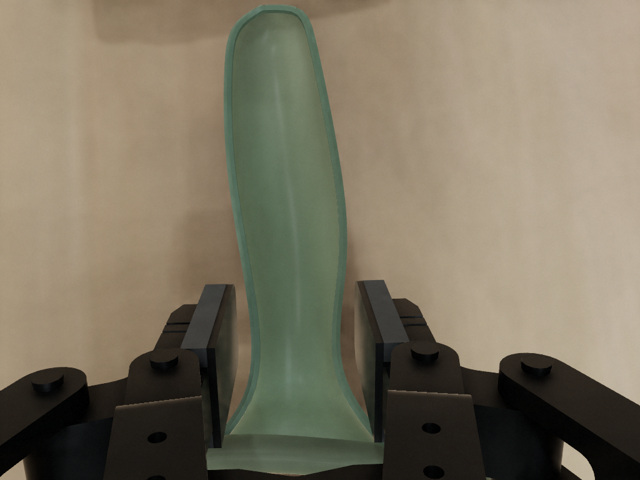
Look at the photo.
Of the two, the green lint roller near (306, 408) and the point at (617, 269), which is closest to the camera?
green lint roller near (306, 408)
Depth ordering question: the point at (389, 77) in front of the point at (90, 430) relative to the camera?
no
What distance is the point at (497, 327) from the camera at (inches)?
9.0
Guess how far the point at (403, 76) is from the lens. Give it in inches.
9.6
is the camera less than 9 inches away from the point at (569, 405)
yes
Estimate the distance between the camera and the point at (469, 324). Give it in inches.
9.0
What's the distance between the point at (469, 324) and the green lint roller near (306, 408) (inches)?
3.5
